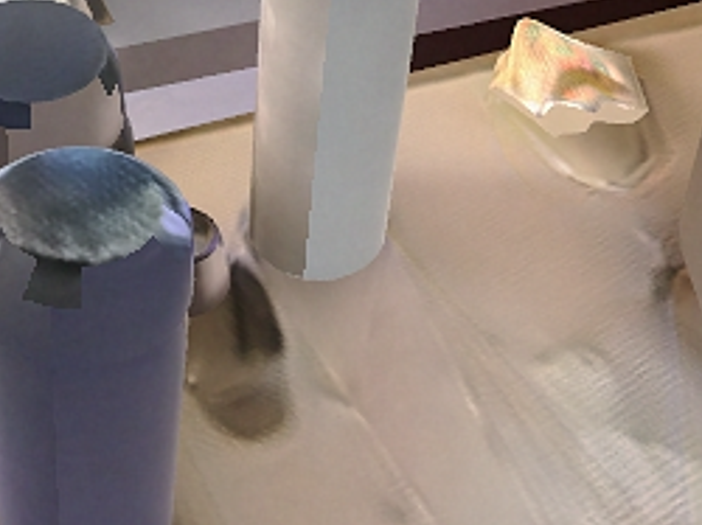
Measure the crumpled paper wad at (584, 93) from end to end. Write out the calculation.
True size ≈ 7.9 cm
Edges: (497, 60), (642, 116)
Apparent size = √((642 − 497)² + (116 − 60)²) = 155 px
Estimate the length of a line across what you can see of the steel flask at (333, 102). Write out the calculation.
True size ≈ 6.5 cm
Edges: (255, 95), (404, 110)
Apparent size = √((404 − 255)² + (110 − 95)²) = 150 px
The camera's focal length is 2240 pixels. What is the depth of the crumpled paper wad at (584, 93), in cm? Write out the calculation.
Distance = focal length × true size / apparent size = 2240 × 7.9 / 155 = 114.2 cm
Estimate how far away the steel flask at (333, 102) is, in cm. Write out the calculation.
Distance = focal length × true size / apparent size = 2240 × 6.5 / 150 = 97.1 cm
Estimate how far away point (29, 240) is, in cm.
79.9
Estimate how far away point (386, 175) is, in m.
1.012
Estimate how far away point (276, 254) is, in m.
1.043
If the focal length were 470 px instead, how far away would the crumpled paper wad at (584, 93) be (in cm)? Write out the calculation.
Distance = focal length × true size / apparent size = 470 × 7.9 / 155 = 24.0 cm
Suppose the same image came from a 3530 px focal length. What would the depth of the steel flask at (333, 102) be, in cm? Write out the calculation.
Distance = focal length × true size / apparent size = 3530 × 6.5 / 150 = 153.0 cm
